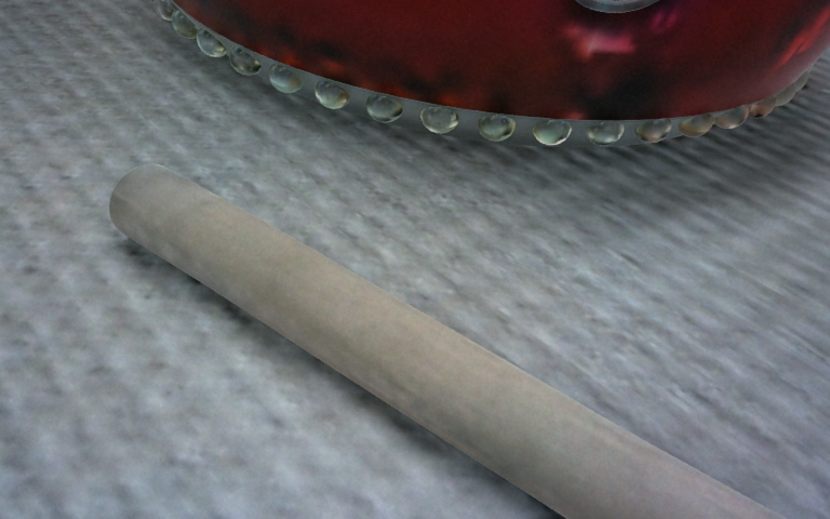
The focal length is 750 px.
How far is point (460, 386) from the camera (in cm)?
10.8
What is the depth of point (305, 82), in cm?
19.3
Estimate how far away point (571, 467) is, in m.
0.100
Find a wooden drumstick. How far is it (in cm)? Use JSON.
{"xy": [296, 296], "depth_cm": 12.0}
